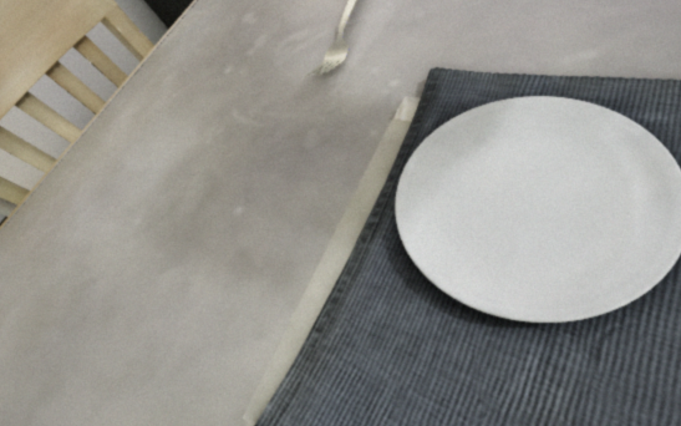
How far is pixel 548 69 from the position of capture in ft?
0.837

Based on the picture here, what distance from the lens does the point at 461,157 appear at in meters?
0.234

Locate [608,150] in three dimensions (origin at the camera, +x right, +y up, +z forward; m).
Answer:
(0.146, 0.035, 0.202)

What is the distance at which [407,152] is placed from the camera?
25.6cm

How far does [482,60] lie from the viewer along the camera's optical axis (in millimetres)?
281

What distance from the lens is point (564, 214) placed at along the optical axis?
19.5cm

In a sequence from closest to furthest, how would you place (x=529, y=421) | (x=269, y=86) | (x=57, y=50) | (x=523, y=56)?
(x=529, y=421) < (x=523, y=56) < (x=269, y=86) < (x=57, y=50)

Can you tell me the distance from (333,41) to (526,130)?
8.78 inches

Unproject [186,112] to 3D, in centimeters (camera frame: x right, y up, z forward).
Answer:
(-17.9, 11.6, 40.7)

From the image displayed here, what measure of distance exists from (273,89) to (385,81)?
0.122m

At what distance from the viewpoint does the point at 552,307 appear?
0.573ft

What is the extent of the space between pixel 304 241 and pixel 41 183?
421mm

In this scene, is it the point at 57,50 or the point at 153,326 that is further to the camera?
the point at 57,50

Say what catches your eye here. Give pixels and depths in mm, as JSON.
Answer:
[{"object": "white plate", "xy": [471, 191], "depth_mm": 220}, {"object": "chair", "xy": [28, 26], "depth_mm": 503}]

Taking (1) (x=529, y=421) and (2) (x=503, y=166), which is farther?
(2) (x=503, y=166)

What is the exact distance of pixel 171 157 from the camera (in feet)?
1.233

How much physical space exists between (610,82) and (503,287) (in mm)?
152

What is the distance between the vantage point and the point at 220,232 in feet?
0.977
